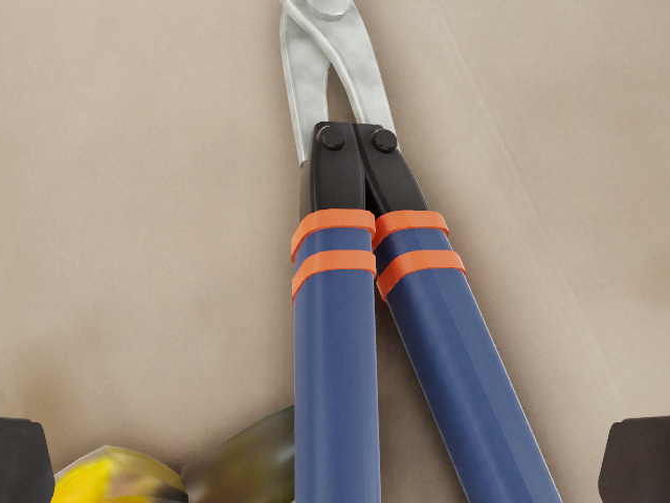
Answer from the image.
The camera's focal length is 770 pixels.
Between the spot at (504, 375) and the spot at (470, 399), what's the distance in cm? Roughly is fine. Just the number.
1
i need the depth for the spot at (525, 494)
Report lengths in cm. Roughly is fine. Just the number.
17
Which of the two, the spot at (325, 194) or the spot at (102, 490), is further from the camera?
spot at (325, 194)
What's the distance between the spot at (102, 490) and the spot at (525, 494) in cm? Roughly is fine. Just the number.
10
Are the camera and the spot at (300, 415) less than 13 centimeters apart?
no
From this vantage point, how far off is the spot at (504, 375) in cm? Roughly is fine. Just the number.
19
Report the depth value at the spot at (492, 388). Report lengths in cm. Roughly is fine. Just the number.
19
Estimate the distance from the camera to the spot at (470, 399). Report lengths in cm. Roughly is fine. Just the number.
18
